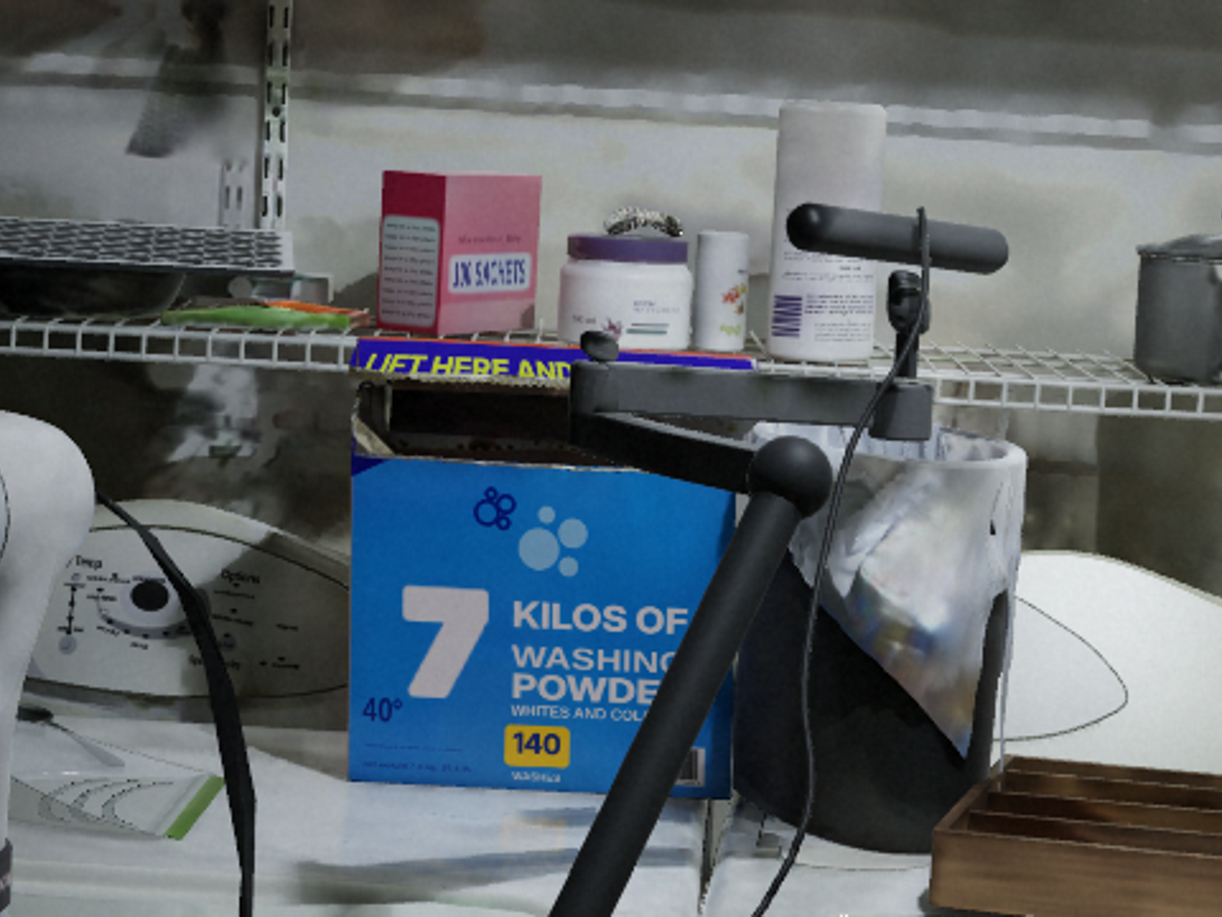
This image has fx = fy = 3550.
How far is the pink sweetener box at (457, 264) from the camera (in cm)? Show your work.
Physical size ≈ 12.9 cm
Edge pixels: (454, 333), (462, 170)
Apparent size = √((462 − 454)² + (333 − 170)²) = 163 px
Depth = focal length × physical size ÷ apparent size = 3550 × 12.9 ÷ 163 = 281.0 cm
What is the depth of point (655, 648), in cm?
255.5
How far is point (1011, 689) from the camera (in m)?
2.74
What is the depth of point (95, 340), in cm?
305.1
